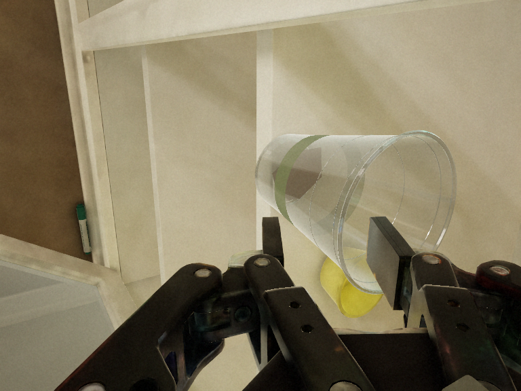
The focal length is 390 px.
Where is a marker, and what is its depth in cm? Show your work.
Position in the image: (83, 222)
Endpoints: (79, 203), (88, 254)
Size in pixels = sqrt((88 - 79)**2 + (254 - 203)**2) = 52 px
Actual size ~ 12.5 cm
Depth = focal length * actual size / size in pixels = 390 * 12.5 / 52 = 93.8 cm
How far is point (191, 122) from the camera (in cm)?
54.1
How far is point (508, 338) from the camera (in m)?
0.12
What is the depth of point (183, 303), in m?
0.10
